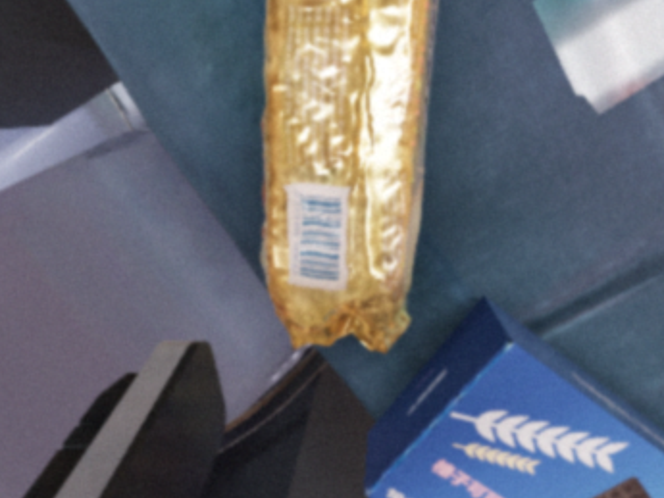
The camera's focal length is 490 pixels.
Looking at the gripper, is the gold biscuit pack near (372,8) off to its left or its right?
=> The answer is left.
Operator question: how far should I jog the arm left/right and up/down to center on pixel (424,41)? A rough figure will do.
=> The offset is 0 centimetres left and 5 centimetres up.
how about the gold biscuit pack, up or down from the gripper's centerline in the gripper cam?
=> Up, in the camera frame.
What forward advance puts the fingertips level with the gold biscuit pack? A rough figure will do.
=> About 9 centimetres, forward only.
